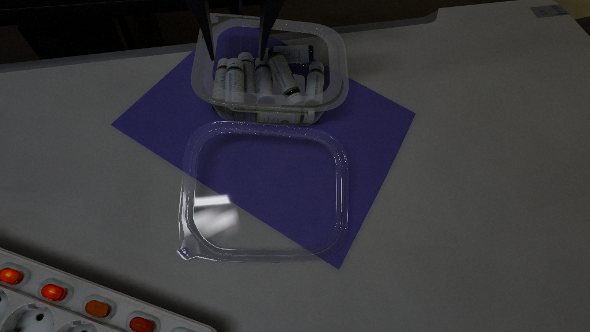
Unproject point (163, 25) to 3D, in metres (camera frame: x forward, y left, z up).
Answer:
(1.466, 0.591, 0.635)

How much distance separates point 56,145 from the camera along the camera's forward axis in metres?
0.387

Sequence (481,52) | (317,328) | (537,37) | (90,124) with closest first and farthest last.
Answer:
1. (317,328)
2. (90,124)
3. (481,52)
4. (537,37)

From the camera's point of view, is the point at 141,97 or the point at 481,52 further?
the point at 481,52

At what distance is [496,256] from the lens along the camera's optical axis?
39.8 centimetres

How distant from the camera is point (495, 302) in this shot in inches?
14.64

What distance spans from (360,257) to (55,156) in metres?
0.375

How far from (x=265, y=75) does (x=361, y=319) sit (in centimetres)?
32.0

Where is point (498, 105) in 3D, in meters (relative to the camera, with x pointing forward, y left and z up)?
(0.513, -0.321, 0.095)

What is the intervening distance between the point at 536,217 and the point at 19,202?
0.623 meters

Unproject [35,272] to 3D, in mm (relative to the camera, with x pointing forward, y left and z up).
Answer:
(294, 234, -96)

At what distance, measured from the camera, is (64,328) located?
279mm

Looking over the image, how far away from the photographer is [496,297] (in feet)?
1.229

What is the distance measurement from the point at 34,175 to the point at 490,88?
2.123 feet

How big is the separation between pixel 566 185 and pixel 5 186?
0.709m

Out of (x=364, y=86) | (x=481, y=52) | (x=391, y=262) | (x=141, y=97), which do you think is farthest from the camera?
(x=481, y=52)

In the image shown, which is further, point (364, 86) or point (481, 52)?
point (481, 52)

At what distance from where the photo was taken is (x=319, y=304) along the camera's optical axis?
0.346 m

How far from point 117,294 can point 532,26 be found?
0.790m

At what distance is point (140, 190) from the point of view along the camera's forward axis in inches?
14.80

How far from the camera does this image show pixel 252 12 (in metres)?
1.581

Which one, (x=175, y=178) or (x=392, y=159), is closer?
(x=175, y=178)

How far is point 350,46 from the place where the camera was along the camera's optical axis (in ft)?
1.737
